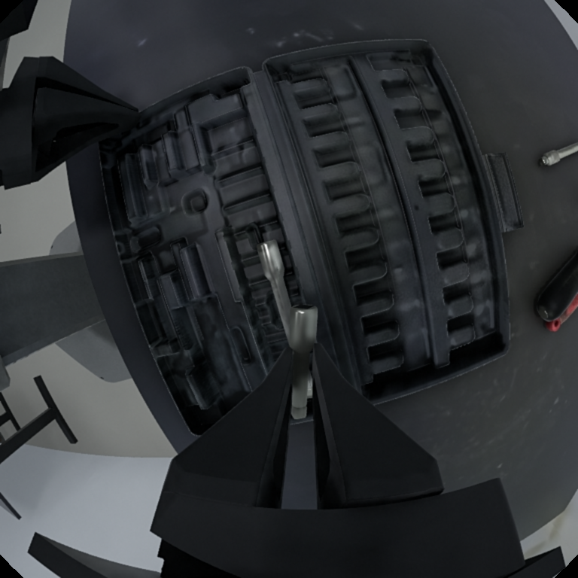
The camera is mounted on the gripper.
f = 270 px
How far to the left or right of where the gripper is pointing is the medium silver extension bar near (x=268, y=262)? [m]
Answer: Should be 0.019 metres left.
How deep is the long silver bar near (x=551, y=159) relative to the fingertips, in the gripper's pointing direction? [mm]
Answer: About 83 millimetres.
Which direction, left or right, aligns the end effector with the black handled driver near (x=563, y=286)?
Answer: Right!
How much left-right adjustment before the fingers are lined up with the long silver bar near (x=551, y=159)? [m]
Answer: 0.199 metres right.
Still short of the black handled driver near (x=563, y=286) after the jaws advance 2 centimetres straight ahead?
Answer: Yes.
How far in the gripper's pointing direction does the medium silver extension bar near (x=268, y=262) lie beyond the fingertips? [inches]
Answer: Around 1.6 inches forward.
